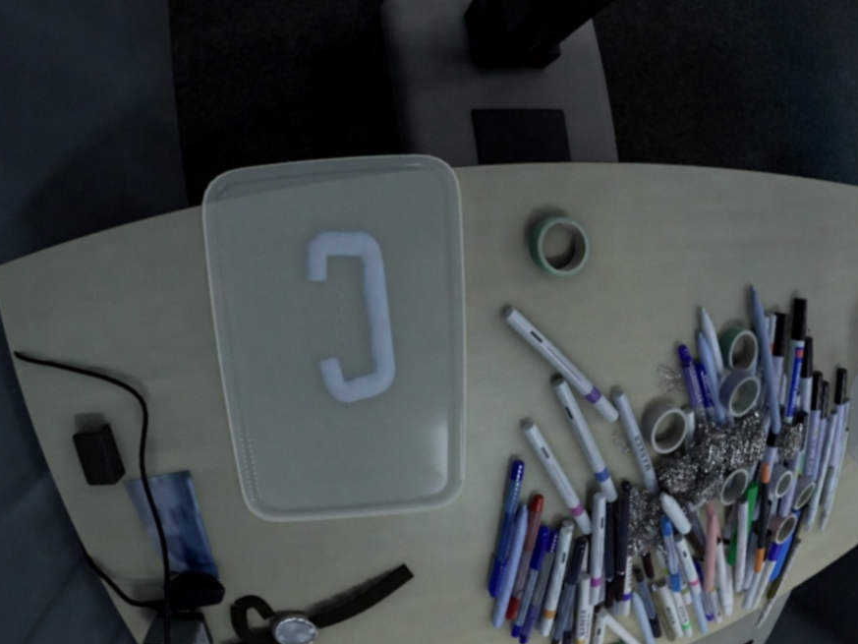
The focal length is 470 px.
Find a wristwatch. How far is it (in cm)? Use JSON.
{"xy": [287, 629], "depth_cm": 40.4}
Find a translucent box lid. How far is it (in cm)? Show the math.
Position in the image: (384, 280)
Edge pixels: (217, 347), (465, 328)
Size in the image = sqrt((465 - 217)^2 + (347 - 328)^2) = 249 px
Actual size: about 17.8 cm
Distance from the camera = focal length * actual size / size in the image = 470 * 17.8 / 249 = 33.6 cm
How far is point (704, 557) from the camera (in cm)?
40.9
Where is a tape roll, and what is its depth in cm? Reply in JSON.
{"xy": [678, 418], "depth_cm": 36.5}
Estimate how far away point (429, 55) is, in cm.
74.7
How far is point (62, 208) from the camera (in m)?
0.48
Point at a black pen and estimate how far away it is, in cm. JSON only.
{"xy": [624, 515], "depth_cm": 36.9}
